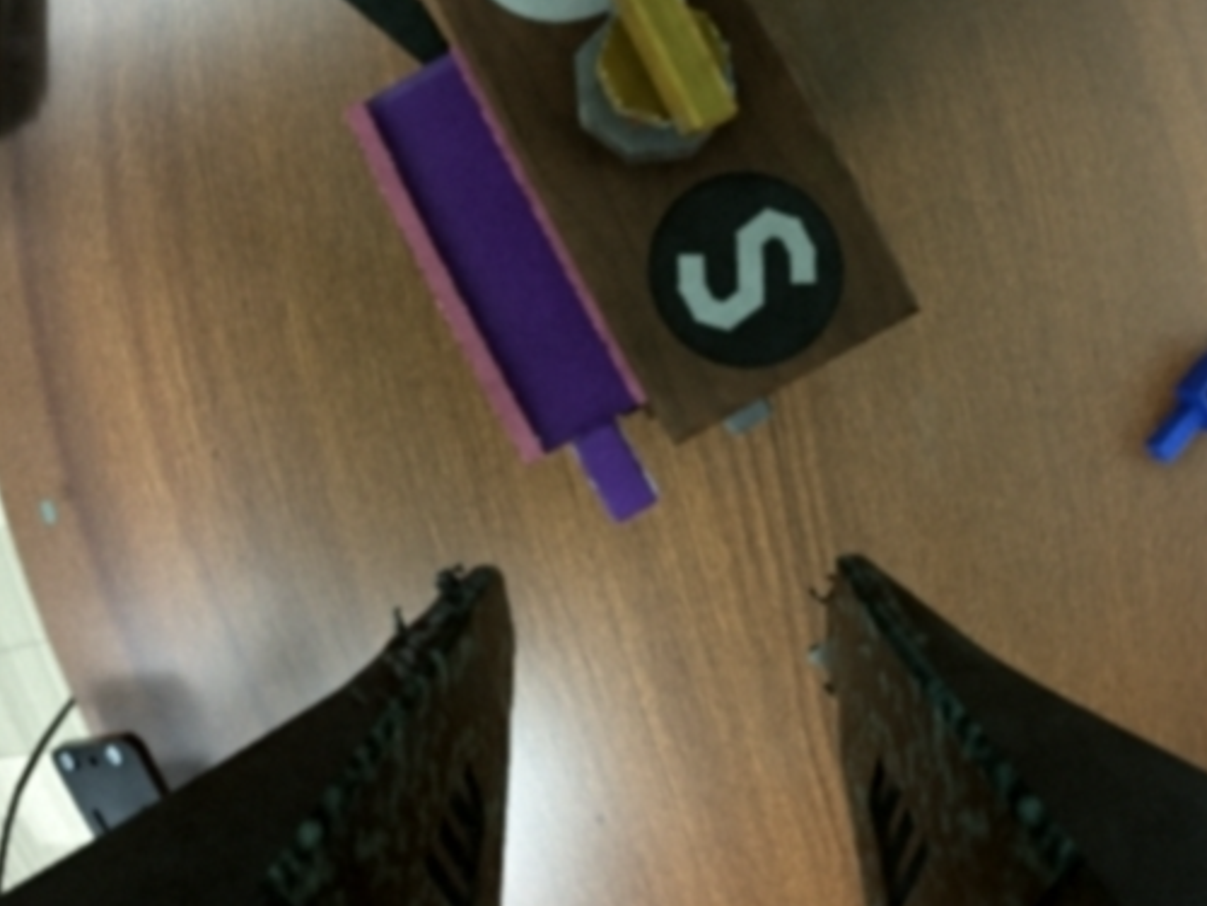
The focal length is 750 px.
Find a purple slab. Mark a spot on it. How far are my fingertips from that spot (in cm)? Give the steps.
Where the fingertips would meet: at (669, 599), depth ≈ 9.7 cm
Purple slab: at (474, 194), depth ≈ 19.4 cm
Ahead = object depth - fingertip depth = 19.4 - 9.7 = 9.7 cm
Right of the fingertips ≈ -5.9 cm
Down from the fingertips ≈ -8.3 cm
Straight-line distance = √(ahead² + right² + down²) = √(9.7² + (-5.9)² + (-8.3)²) = 14.1 cm
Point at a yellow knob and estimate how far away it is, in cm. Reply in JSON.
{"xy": [645, 66], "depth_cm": 11.3}
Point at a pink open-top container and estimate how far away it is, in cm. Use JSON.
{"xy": [406, 218], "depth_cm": 18.9}
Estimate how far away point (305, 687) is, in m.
0.30
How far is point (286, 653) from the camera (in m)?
0.30
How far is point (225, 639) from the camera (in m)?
0.30
